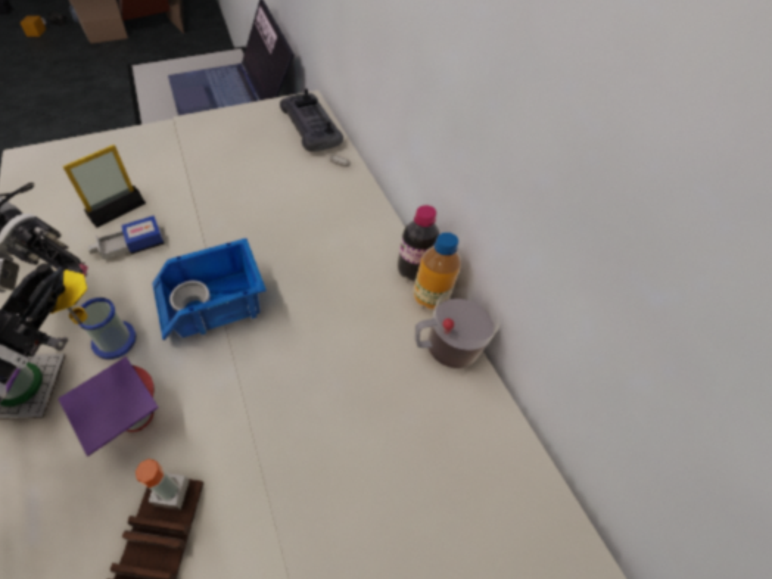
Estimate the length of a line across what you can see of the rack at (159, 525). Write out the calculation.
Actual span ≈ 7.8 cm
Edges: (123, 531), (185, 548)
Apparent span = √((185 − 123)² + (548 − 531)²) = 64 px
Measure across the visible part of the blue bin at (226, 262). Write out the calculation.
Actual span ≈ 18.5 cm
Edges: (156, 304), (260, 276)
Apparent span = √((260 − 156)² + (304 − 276)²) = 108 px
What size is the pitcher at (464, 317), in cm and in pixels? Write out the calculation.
Actual span ≈ 12.7 cm
Edges: (433, 357), (483, 294)
Apparent span = √((483 − 433)² + (357 − 294)²) = 80 px
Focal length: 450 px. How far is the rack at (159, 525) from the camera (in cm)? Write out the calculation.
Depth = focal length × actual span / apparent span = 450 × 7.8 / 64 = 54.8 cm
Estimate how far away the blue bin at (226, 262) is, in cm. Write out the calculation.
Depth = focal length × actual span / apparent span = 450 × 18.5 / 108 = 77.1 cm
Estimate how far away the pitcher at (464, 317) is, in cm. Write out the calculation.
Depth = focal length × actual span / apparent span = 450 × 12.7 / 80 = 71.4 cm
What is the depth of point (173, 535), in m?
0.573
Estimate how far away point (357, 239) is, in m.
0.905
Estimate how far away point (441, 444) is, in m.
0.653
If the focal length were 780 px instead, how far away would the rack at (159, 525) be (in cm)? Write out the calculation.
Depth = focal length × actual span / apparent span = 780 × 7.8 / 64 = 95.1 cm
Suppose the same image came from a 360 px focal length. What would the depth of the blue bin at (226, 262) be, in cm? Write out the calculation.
Depth = focal length × actual span / apparent span = 360 × 18.5 / 108 = 61.7 cm
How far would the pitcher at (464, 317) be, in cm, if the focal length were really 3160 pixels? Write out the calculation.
Depth = focal length × actual span / apparent span = 3160 × 12.7 / 80 = 501.6 cm
